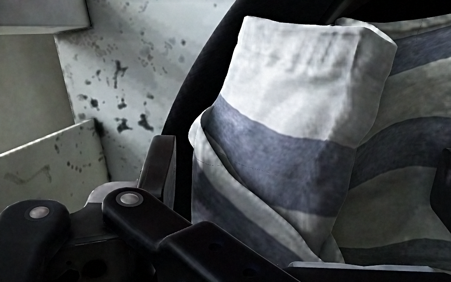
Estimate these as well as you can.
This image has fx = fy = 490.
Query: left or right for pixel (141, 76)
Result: The answer is left.
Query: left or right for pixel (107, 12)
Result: The answer is left.
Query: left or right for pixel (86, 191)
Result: The answer is left.
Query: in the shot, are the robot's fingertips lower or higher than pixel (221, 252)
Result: In the shot, the robot's fingertips appear higher than pixel (221, 252).
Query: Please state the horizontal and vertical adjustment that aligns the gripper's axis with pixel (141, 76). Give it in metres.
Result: Go 0.077 m left and 0.017 m down.
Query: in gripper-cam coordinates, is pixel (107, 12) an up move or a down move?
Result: Shift up.
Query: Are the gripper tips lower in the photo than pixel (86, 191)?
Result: No.
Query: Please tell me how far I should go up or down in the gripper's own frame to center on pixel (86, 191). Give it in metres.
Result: It's 0.080 m down in the gripper's frame.
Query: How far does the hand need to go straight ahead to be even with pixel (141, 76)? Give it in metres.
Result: About 0.151 m along the axis.
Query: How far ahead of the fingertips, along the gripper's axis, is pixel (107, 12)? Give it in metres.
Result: That'd be 0.161 m.
